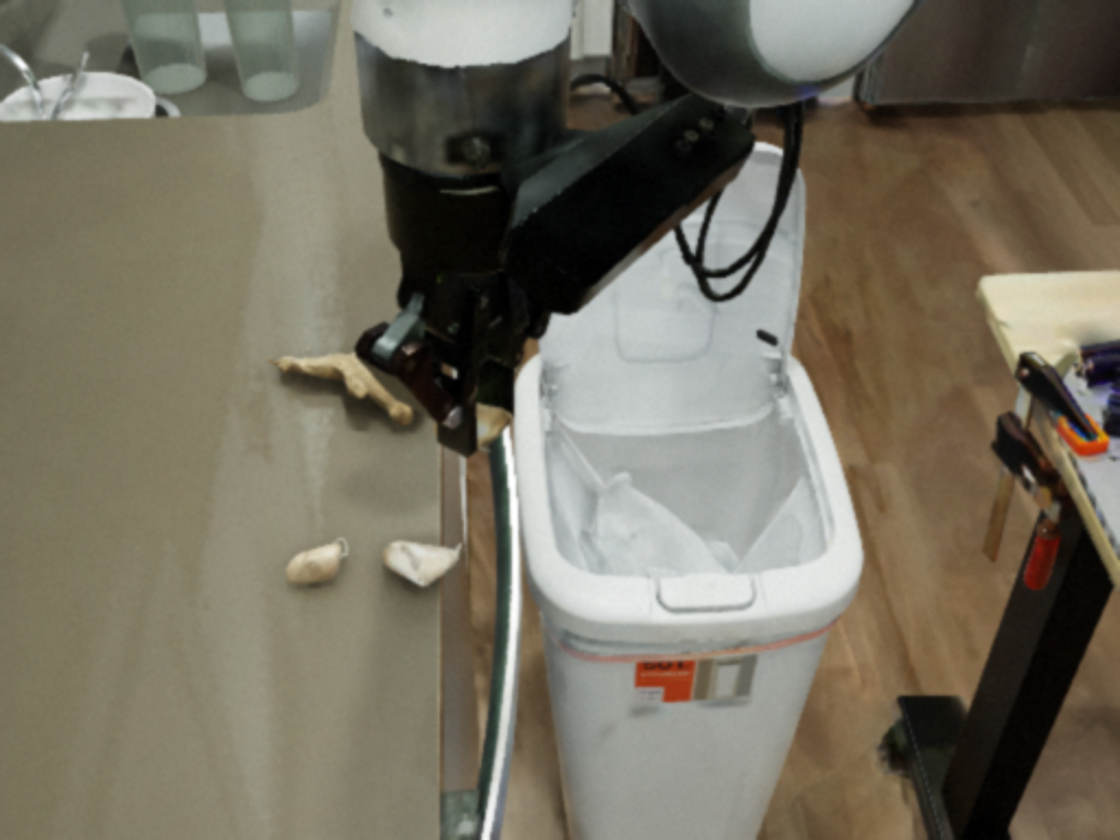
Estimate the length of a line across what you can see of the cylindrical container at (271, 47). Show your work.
Real size ≈ 6.9 cm
Endpoints: (234, 51), (294, 46)
Size in pixels = √((294 − 234)² + (51 − 46)²) = 60 px
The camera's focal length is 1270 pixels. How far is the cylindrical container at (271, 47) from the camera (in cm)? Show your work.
Depth = focal length × real size ÷ size in pixels = 1270 × 6.9 ÷ 60 = 146.1 cm
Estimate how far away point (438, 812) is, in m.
0.580
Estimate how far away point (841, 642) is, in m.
1.796
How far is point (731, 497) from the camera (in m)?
1.523
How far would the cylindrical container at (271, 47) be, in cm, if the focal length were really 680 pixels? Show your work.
Depth = focal length × real size ÷ size in pixels = 680 × 6.9 ÷ 60 = 78.2 cm
